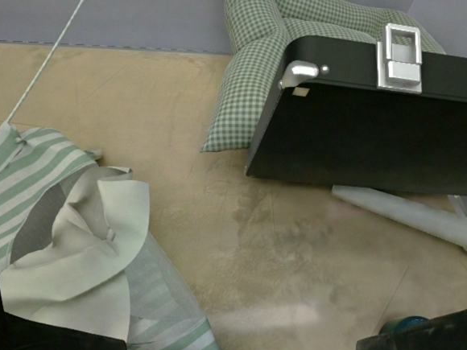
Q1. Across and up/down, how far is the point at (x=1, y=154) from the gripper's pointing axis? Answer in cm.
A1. 22.6 centimetres left, 5.6 centimetres up

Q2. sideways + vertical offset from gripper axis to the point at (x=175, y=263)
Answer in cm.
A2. 8.4 centimetres left, 6.0 centimetres down

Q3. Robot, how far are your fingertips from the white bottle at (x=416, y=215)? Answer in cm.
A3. 31.2 centimetres

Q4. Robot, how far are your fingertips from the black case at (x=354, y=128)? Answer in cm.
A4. 14.4 centimetres

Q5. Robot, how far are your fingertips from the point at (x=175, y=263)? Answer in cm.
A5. 21.8 centimetres

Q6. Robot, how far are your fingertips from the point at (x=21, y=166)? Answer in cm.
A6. 27.8 centimetres

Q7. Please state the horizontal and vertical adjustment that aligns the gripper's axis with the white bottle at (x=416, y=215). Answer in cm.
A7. 19.6 centimetres right, 2.1 centimetres down

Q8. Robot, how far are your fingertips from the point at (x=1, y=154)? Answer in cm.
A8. 28.6 centimetres

